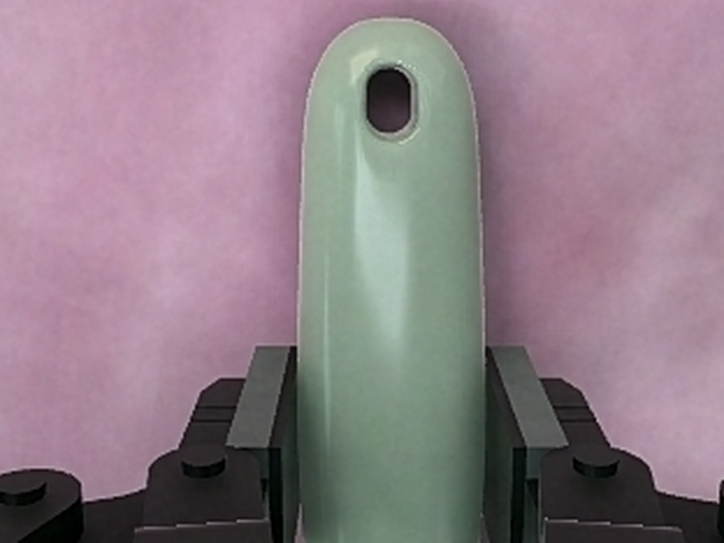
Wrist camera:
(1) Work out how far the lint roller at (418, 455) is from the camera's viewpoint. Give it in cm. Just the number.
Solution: 15
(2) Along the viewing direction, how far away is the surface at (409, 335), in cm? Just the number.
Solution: 15
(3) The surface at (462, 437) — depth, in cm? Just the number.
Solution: 15
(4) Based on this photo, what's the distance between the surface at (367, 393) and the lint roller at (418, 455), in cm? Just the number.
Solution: 1
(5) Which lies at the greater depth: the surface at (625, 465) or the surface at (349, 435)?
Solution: surface at (349, 435)
